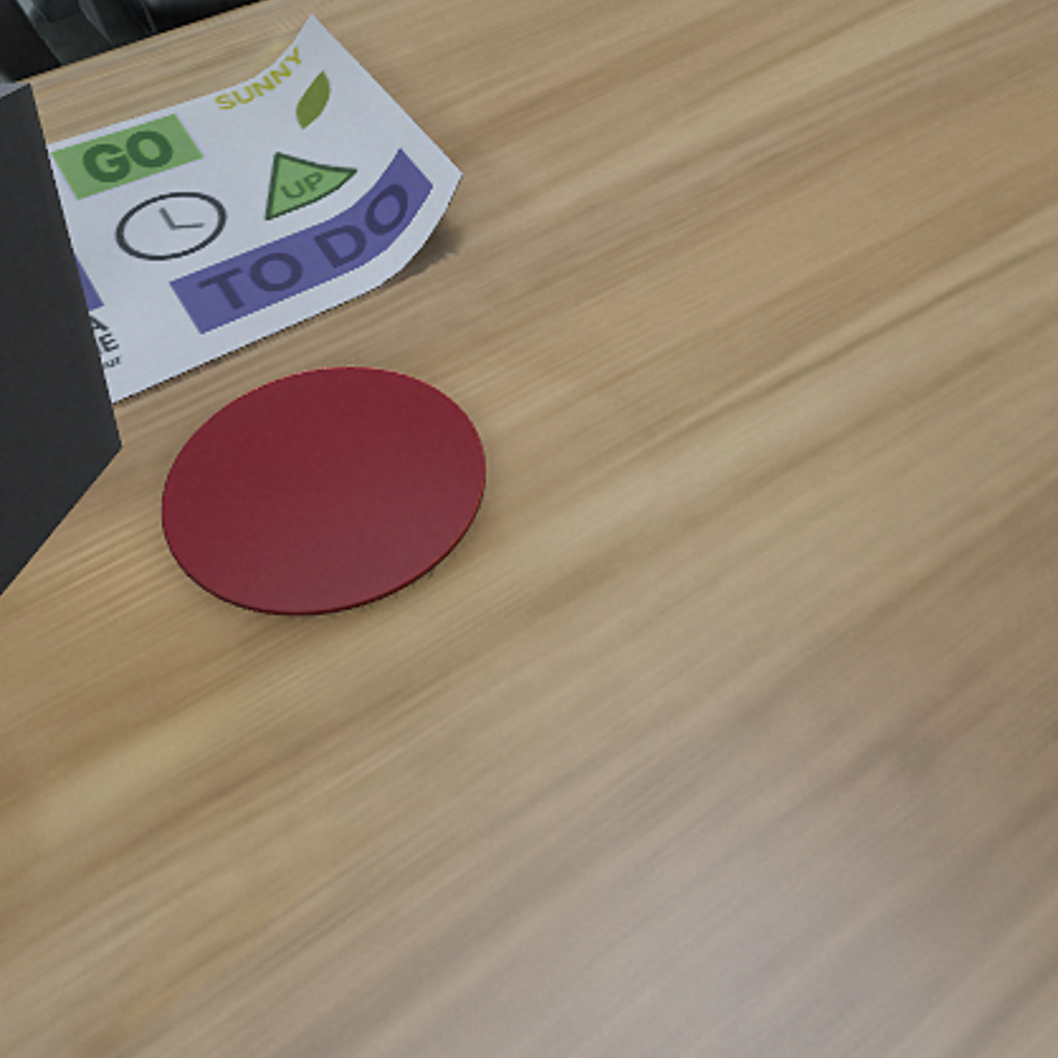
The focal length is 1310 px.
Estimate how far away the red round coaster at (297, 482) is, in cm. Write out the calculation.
Actual size ≈ 8.8 cm
Edges: (167, 543), (480, 439)
Size in the image = √((480 - 167)² + (543 - 439)²) = 330 px
Depth = focal length × actual size / size in the image = 1310 × 8.8 / 330 = 34.9 cm
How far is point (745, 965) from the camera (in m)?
0.28
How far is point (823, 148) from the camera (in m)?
0.49
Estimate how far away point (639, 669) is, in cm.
33.3
